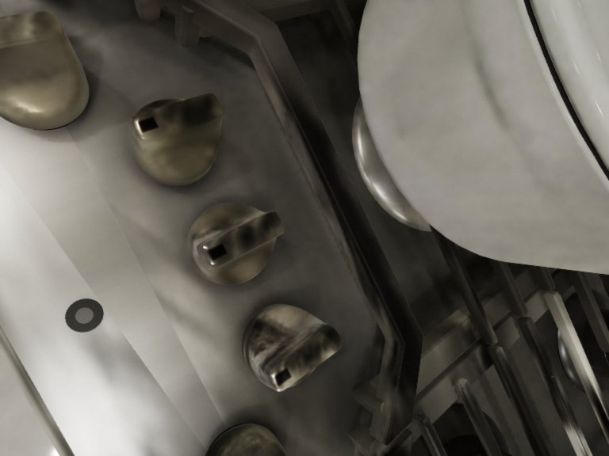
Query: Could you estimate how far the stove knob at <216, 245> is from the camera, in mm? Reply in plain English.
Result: Its depth is about 157 millimetres.
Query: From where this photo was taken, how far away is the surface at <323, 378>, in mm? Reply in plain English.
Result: Depth: 221 millimetres.
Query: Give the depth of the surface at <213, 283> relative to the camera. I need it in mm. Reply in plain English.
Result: Approximately 201 millimetres.
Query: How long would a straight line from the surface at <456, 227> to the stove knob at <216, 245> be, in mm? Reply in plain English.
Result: About 119 millimetres, straight-line.
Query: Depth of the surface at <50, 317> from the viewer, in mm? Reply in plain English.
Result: Roughly 170 millimetres from the viewpoint.
